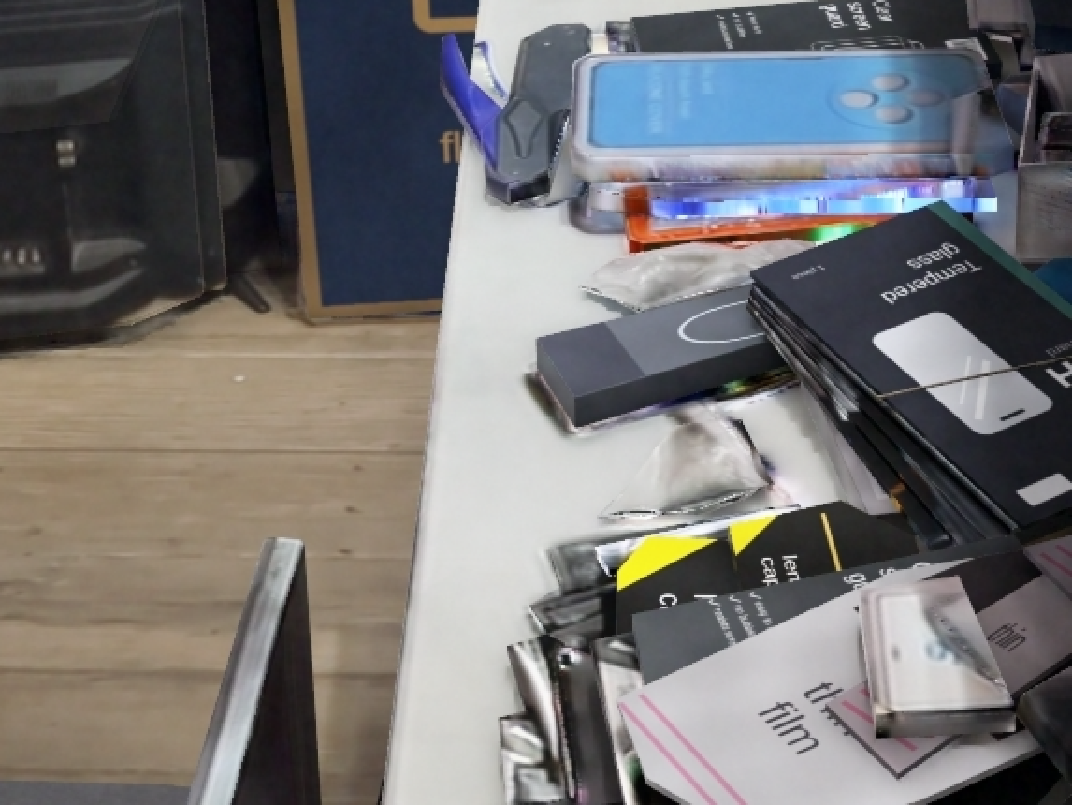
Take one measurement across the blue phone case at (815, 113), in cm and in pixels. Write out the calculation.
Physical span ≈ 19.8 cm
Edge pixels: (570, 118), (1000, 111)
Span in the image = sqrt((1000 - 570)^2 + (118 - 111)^2) = 430 px
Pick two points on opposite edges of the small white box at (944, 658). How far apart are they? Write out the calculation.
Physical span ≈ 4.3 cm
Edge pixels: (866, 669), (991, 652)
Span in the image = sqrt((991 - 866)^2 + (669 - 652)^2) = 126 px
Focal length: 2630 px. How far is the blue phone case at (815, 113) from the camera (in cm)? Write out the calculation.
Depth = focal length * physical span / span in the image = 2630 * 19.8 / 430 = 121.1 cm
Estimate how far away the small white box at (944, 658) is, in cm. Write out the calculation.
Depth = focal length * physical span / span in the image = 2630 * 4.3 / 126 = 89.8 cm
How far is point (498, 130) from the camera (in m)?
1.271
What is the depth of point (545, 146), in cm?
125.4
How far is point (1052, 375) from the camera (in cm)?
103.9
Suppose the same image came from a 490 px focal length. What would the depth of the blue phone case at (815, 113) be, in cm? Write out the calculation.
Depth = focal length * physical span / span in the image = 490 * 19.8 / 430 = 22.6 cm
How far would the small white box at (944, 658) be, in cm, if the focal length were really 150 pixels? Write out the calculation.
Depth = focal length * physical span / span in the image = 150 * 4.3 / 126 = 5.1 cm
